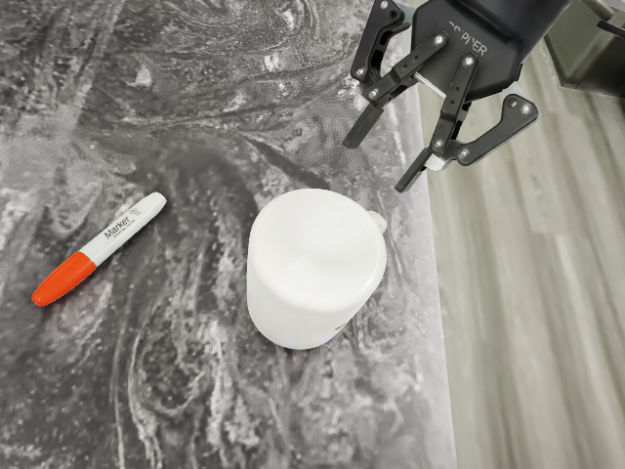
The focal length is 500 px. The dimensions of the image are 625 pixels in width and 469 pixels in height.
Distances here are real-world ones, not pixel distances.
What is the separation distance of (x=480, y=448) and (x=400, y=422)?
1.140 m

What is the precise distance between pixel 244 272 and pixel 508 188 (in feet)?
5.544

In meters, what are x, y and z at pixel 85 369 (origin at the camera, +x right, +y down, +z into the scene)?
(-0.173, 0.103, 0.381)

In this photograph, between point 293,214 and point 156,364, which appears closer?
point 293,214

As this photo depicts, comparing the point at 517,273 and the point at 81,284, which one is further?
the point at 517,273

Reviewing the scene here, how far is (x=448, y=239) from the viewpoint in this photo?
1734mm

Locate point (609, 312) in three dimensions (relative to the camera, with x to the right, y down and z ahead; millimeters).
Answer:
(1012, 264, 1702)

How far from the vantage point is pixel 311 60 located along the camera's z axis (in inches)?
24.11

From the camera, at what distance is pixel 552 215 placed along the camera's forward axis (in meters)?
1.884

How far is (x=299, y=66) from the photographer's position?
0.602 m

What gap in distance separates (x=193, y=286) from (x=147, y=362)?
2.89 inches

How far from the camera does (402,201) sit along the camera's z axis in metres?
0.524

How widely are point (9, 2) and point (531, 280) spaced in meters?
1.636

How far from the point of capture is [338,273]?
34.5 centimetres

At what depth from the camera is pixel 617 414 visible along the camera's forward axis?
1511 millimetres

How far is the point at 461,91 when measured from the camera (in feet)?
1.088

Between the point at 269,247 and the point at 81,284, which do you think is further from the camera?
the point at 81,284
